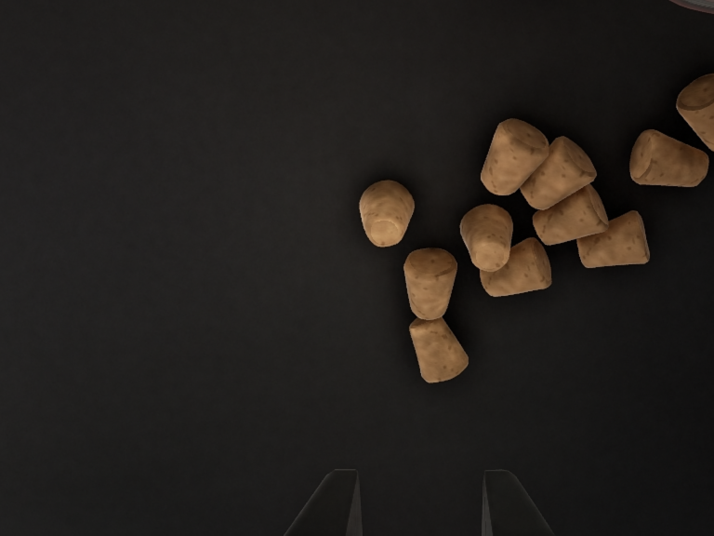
Could you work out the distance between the tan cork at (383, 218) and the spot at pixel (579, 185)?
a: 1.1 inches
b: 1.9 inches
Answer: a
Tell me how far into the scene the tan cork at (383, 218) sits, measured from the camera.
a: 5.4 inches
b: 3.5 inches
c: 2.3 inches
d: 1.5 inches
Answer: a
Along the viewing direction, how far away is the spot at pixel (525, 74)?
a: 3.1 inches
b: 5.4 inches
Answer: b
Camera-to-loose cork at (437, 360) range?
a: 6.0 inches
b: 11.8 inches
Answer: a
Camera distance of the spot at pixel (579, 185)?
a: 5.4 inches
b: 11.5 inches
Answer: a
